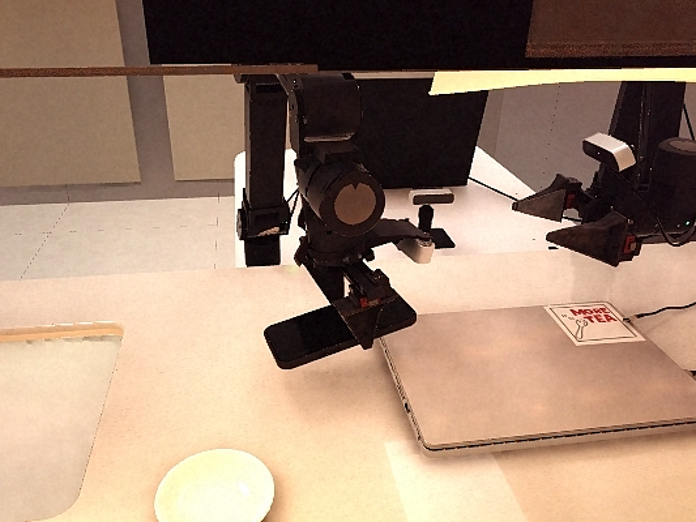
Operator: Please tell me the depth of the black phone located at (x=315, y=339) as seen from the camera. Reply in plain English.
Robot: The depth of the black phone located at (x=315, y=339) is 65 cm.
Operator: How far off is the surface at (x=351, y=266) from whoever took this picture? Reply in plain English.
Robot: The estimated depth of the surface at (x=351, y=266) from the camera is 61 cm.
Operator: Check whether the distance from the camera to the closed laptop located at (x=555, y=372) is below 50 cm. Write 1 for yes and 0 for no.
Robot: 0
